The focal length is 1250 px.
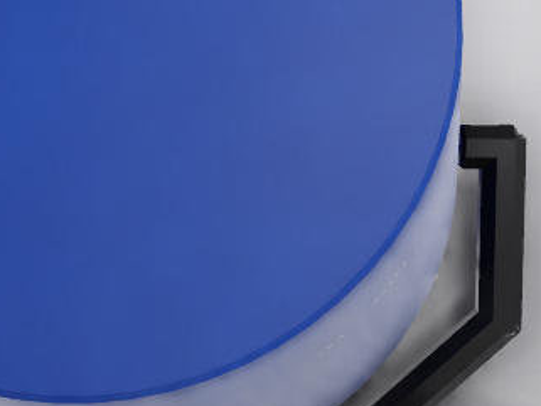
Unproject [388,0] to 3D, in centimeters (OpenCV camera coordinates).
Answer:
(0.6, -1.0, 5.9)

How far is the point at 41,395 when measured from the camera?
5.6 centimetres

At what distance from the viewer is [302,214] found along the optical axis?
0.057m

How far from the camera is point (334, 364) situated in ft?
0.230

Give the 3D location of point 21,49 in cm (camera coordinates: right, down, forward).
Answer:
(-1.2, -0.7, 5.9)

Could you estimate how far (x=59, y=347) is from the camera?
5.6 centimetres

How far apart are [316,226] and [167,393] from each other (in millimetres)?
10

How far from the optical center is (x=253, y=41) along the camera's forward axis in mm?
59

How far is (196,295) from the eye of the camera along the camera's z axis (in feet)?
0.186

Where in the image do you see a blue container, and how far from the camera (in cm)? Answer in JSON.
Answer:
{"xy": [189, 196], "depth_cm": 5.8}

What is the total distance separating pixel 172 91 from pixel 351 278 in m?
0.012

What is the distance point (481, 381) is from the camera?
9.2 cm

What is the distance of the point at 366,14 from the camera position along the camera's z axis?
0.194 ft
